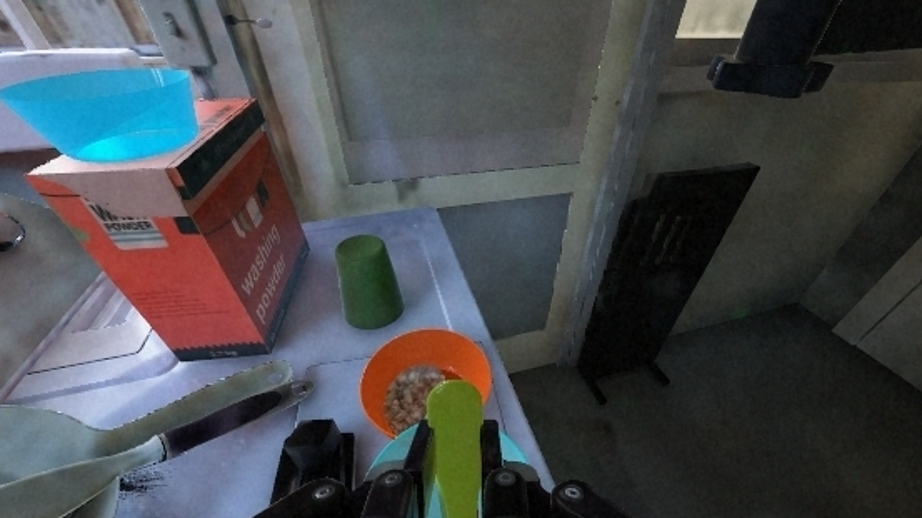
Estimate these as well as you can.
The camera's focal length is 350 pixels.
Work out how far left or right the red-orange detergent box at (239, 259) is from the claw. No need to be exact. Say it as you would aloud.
Left twenty-four centimetres.
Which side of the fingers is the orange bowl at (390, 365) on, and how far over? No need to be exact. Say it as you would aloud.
Left eight centimetres.
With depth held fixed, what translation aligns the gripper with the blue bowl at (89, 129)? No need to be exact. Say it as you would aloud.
Left twenty-seven centimetres and up seventeen centimetres.
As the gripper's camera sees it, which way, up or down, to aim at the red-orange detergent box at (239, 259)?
Up.
